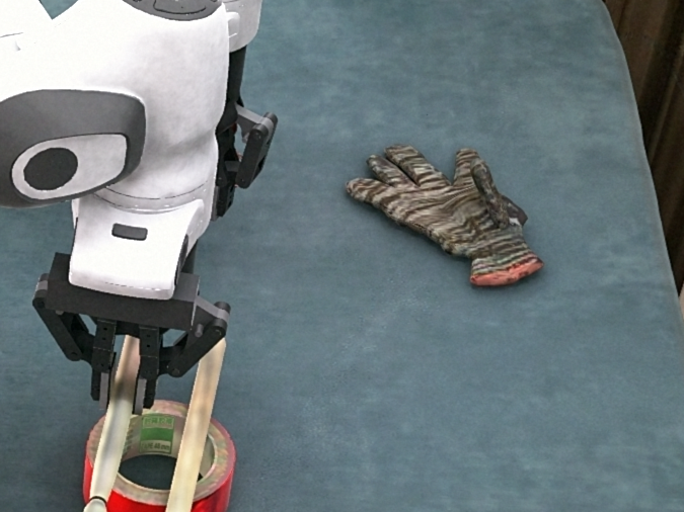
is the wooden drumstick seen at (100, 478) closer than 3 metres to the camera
Yes
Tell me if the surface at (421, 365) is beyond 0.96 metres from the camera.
Yes
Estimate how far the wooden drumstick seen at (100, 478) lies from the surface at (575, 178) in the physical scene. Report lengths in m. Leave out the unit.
0.64
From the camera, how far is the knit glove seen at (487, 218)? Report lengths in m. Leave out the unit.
1.88
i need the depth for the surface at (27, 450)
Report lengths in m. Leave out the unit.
1.64
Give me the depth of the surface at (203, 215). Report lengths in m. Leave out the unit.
1.42
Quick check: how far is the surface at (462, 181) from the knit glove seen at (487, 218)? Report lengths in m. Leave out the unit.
0.06
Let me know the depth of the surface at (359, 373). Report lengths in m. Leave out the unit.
1.75
